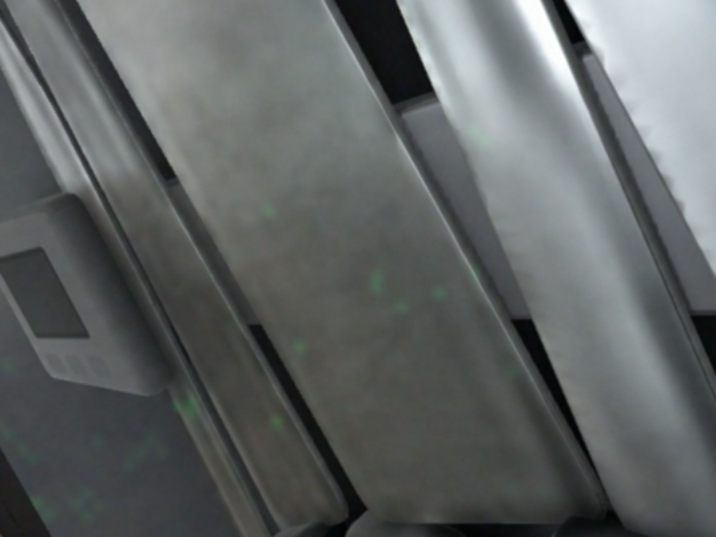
<question>Pixel (677,381) is it farther from camera than pixel (450,388)? (Y/N)</question>
<answer>N.</answer>
<question>Taking 0.3 m as the threshold, is pixel (438,185) beyond it from the camera? (Y/N)</question>
<answer>N.</answer>
<question>How far away does pixel (636,314) sit from the point where this was shot? [m] Number only.</question>
<answer>0.123</answer>
<question>Give me the range from the camera to the timer at (46,290). [m] Number only.</question>
<answer>0.280</answer>
<question>Is pixel (227,262) farther from the camera than pixel (409,213)? (Y/N)</question>
<answer>Y.</answer>
<question>How far are pixel (438,185) and the timer at (46,290) from each other? [m] Number only.</question>
<answer>0.180</answer>
